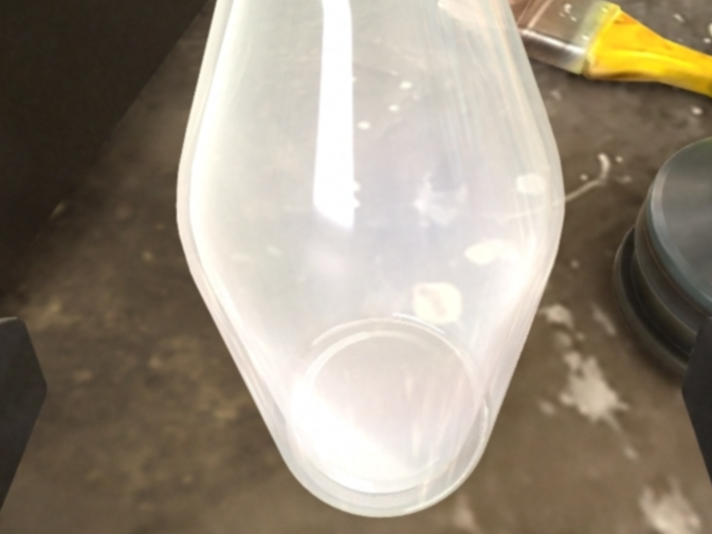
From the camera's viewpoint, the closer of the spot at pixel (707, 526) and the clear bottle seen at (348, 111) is the clear bottle seen at (348, 111).
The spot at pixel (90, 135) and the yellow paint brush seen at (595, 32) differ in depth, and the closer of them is the spot at pixel (90, 135).
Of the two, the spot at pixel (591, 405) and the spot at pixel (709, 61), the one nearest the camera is the spot at pixel (591, 405).
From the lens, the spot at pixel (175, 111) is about 29.5 cm away.
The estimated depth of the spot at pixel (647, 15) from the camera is 32.3 cm.
